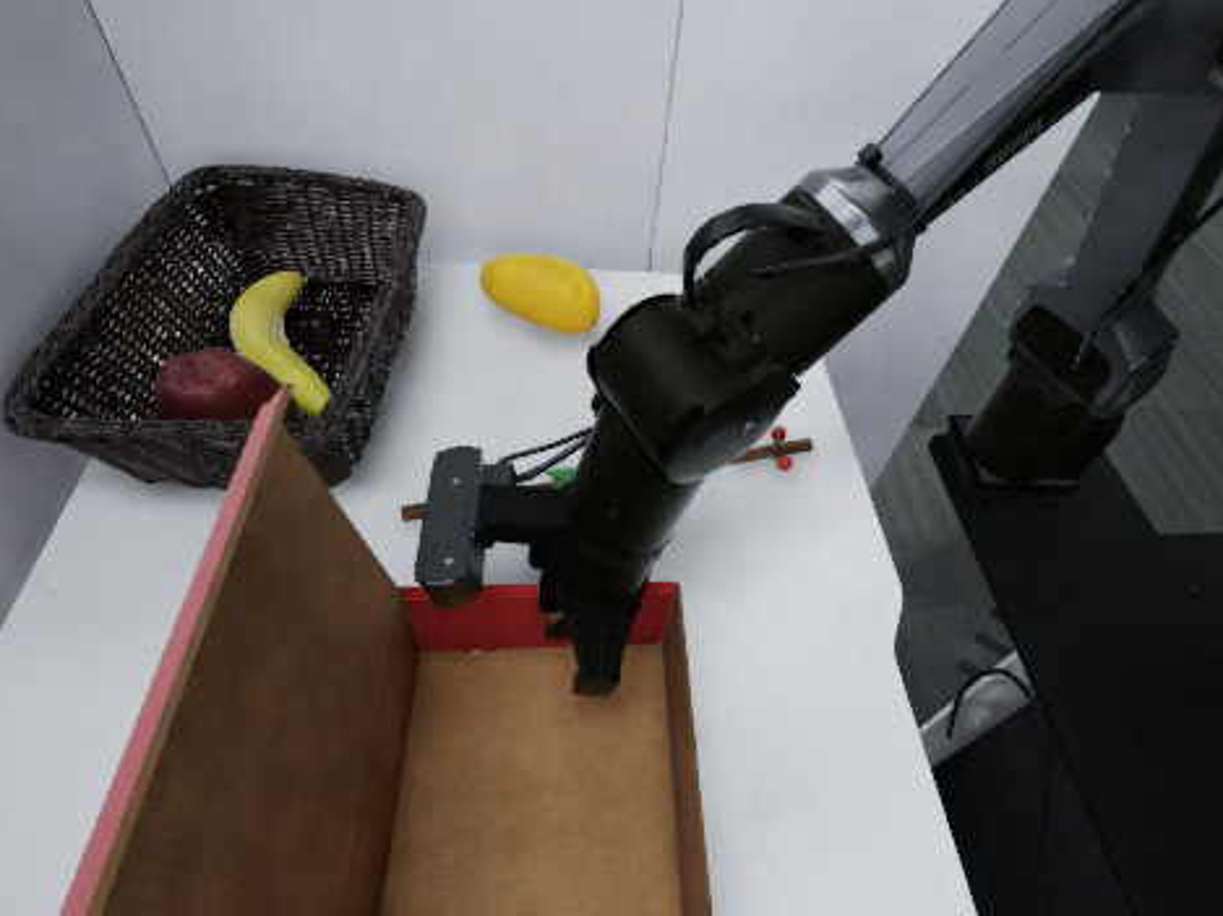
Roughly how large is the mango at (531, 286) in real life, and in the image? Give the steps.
Actual size ≈ 11.8 cm
Edge pixels: (480, 269), (599, 309)
Size in pixels = sqrt((599 - 480)^2 + (309 - 269)^2) = 126 px
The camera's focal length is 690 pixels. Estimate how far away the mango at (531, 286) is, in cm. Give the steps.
Distance from the camera = focal length * actual size / size in pixels = 690 * 11.8 / 126 = 64.6 cm
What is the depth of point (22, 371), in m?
0.416
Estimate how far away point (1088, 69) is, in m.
0.236
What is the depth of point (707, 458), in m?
0.274
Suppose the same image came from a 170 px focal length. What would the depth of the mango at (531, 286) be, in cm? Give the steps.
Distance from the camera = focal length * actual size / size in pixels = 170 * 11.8 / 126 = 15.9 cm
